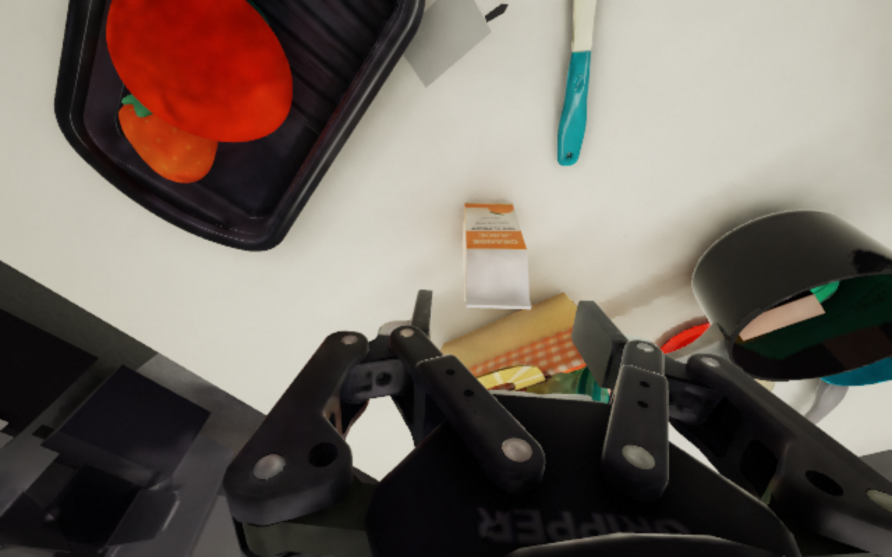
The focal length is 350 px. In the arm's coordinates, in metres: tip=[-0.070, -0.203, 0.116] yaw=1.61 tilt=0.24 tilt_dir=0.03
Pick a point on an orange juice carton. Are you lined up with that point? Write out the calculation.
Orange juice carton: pixel (491, 223)
Where the gripper would land: (485, 198)
Error right in the image ≈ 0.003 m
Error up in the image ≈ -0.003 m
Image right, in the arm's axes = (cos(yaw), sin(yaw)) = (cos(1.61), sin(1.61)) = (-0.039, 0.999)
Image up, in the arm's axes = (-sin(yaw), cos(yaw)) = (-0.999, -0.039)
Move = error right · image right + error up · image up = 0.003 · (-0.039, 0.999) + (-0.003) · (-0.999, -0.039) = (0.003, 0.003) m
Goal = tip + move = (-0.070, -0.203) + (0.003, 0.003) = (-0.067, -0.200) m
Distance to move = √(0.003² + 0.003²) = 0.004 m
Lined up (within 0.02 m)? 0.004 < 0.02, so yes
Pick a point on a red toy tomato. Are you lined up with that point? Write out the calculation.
Red toy tomato: pixel (229, 59)
Where the gripper would land: (485, 198)
Error right in the image ≈ -0.141 m
Error up in the image ≈ 0.090 m
Image right, in the arm's axes = (cos(yaw), sin(yaw)) = (cos(1.61), sin(1.61)) = (-0.039, 0.999)
Image up, in the arm's axes = (-sin(yaw), cos(yaw)) = (-0.999, -0.039)
Move = error right · image right + error up · image up = -0.141 · (-0.039, 0.999) + 0.090 · (-0.999, -0.039) = (-0.084, -0.144) m
Goal = tip + move = (-0.070, -0.203) + (-0.084, -0.144) = (-0.154, -0.347) m
Distance to move = √((-0.084)² + (-0.144)²) = 0.167 m
Lined up (within 0.02 m)? 0.167 ≥ 0.02, so no
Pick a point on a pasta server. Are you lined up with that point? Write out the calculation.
Pasta server: pixel (569, 123)
Where the gripper would land: (485, 198)
Error right in the image ≈ 0.048 m
Error up in the image ≈ 0.061 m
Image right, in the arm's axes = (cos(yaw), sin(yaw)) = (cos(1.61), sin(1.61)) = (-0.039, 0.999)
Image up, in the arm's axes = (-sin(yaw), cos(yaw)) = (-0.999, -0.039)
Move = error right · image right + error up · image up = 0.048 · (-0.039, 0.999) + 0.061 · (-0.999, -0.039) = (-0.063, 0.046) m
Goal = tip + move = (-0.070, -0.203) + (-0.063, 0.046) = (-0.133, -0.157) m
Distance to move = √((-0.063)² + 0.046²) = 0.078 m
Lined up (within 0.02 m)? 0.078 ≥ 0.02, so no
